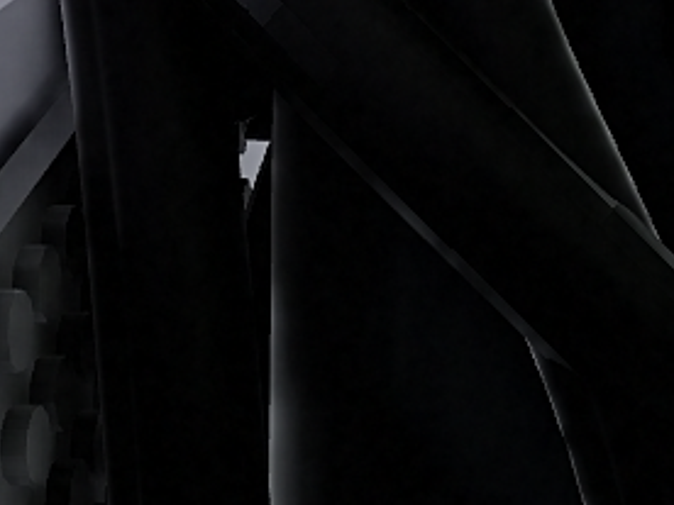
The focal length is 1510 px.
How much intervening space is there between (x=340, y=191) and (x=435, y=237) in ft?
0.064

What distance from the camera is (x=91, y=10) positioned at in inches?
2.45

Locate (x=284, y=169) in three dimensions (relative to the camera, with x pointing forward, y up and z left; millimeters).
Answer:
(84, 5, 3)

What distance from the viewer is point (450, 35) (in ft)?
0.197

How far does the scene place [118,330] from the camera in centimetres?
6.1

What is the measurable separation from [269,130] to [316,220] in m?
0.024

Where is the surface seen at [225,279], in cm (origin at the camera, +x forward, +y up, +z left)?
(6.2, -0.1, 0.4)

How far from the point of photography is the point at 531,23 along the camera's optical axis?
0.060 metres

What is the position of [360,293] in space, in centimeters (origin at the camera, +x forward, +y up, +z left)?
(7.8, -0.2, -0.1)

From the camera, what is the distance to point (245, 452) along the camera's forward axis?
61 mm

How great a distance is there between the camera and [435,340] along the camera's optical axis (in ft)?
0.246

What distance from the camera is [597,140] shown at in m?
0.060

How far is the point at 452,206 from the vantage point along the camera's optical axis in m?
0.058

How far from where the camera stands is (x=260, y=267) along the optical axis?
0.102 metres
